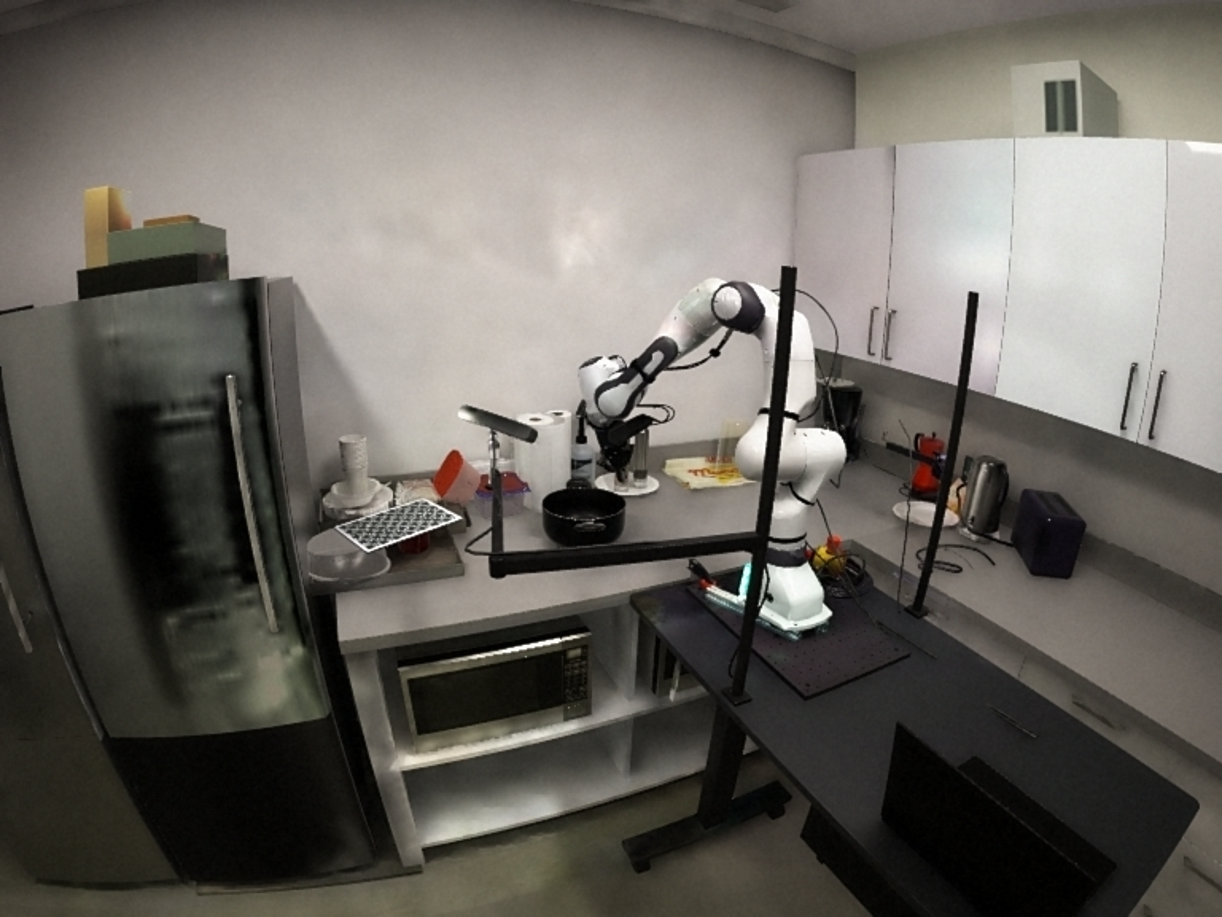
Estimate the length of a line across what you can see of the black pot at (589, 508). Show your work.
True span ≈ 23.1 cm
Edges: (542, 512), (625, 512)
Apparent span = 625 - 542 = 83 px
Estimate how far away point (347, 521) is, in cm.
169.4
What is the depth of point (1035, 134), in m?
1.322
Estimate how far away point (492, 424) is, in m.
1.195
